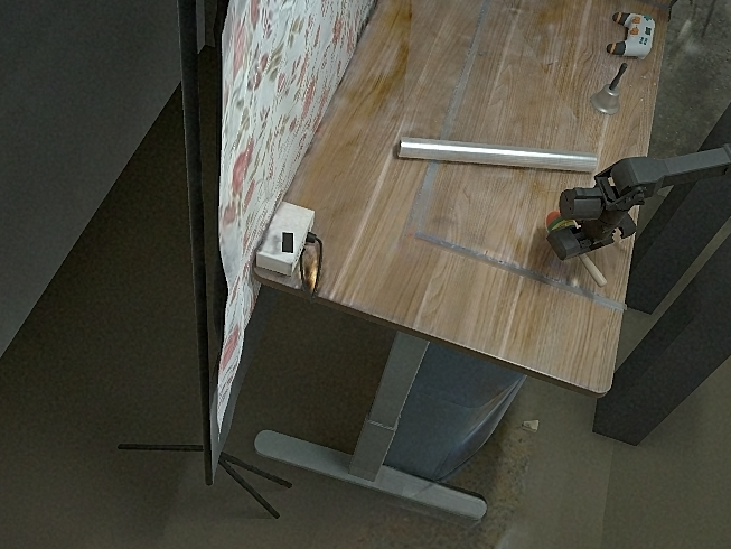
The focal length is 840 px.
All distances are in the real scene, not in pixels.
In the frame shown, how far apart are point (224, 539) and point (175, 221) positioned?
1052mm

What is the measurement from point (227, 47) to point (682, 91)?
7.494 feet

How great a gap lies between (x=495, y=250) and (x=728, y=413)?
1338mm

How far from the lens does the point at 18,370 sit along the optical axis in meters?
2.38

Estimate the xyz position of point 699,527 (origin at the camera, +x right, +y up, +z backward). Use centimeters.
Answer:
(97.0, -73.3, -239.2)

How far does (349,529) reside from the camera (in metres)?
2.25

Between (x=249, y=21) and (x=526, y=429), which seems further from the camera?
(x=526, y=429)

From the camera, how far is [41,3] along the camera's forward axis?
6.608 feet

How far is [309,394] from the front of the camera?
2461 millimetres

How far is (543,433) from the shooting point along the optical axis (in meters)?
2.49

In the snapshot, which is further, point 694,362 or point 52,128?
point 52,128

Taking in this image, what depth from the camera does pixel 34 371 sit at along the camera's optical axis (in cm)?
238.7

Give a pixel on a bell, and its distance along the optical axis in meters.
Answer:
(600,102), 2.019 meters

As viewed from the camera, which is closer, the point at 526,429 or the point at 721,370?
the point at 526,429

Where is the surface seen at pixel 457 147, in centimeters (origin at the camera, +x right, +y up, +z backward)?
(20.1, 27.7, -183.5)

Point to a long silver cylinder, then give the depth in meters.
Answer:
(405, 148), 1.821 meters

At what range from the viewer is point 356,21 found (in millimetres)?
2023

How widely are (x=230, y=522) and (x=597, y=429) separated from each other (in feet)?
3.63

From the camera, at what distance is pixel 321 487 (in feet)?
7.57
